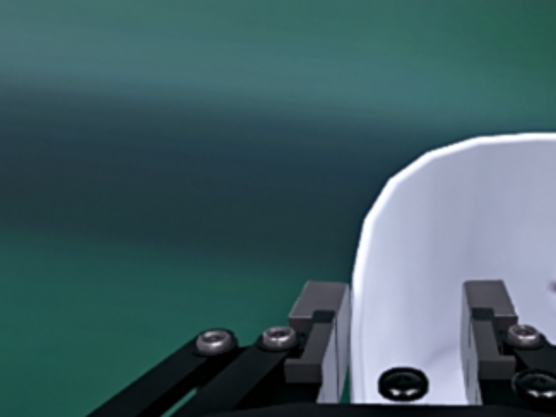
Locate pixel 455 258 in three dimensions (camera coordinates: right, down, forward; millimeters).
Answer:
(55, 16, 180)

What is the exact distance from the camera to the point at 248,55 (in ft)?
1.223

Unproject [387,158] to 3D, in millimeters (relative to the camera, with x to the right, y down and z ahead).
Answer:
(56, -25, 304)

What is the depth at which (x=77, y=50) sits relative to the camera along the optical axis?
399 millimetres

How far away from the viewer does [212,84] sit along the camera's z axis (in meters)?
0.361

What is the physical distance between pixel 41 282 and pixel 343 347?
0.211 meters

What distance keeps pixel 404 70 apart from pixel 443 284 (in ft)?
0.613

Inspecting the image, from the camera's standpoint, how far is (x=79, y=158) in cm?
34.0

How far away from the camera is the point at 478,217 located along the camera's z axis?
16.7 centimetres

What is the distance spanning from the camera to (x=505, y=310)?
100 mm

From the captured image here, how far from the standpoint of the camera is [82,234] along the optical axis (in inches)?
12.08

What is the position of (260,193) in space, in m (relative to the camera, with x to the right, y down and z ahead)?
(-0.006, -0.006, 0.304)

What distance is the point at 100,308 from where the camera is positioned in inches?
10.98

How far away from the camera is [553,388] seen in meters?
0.062
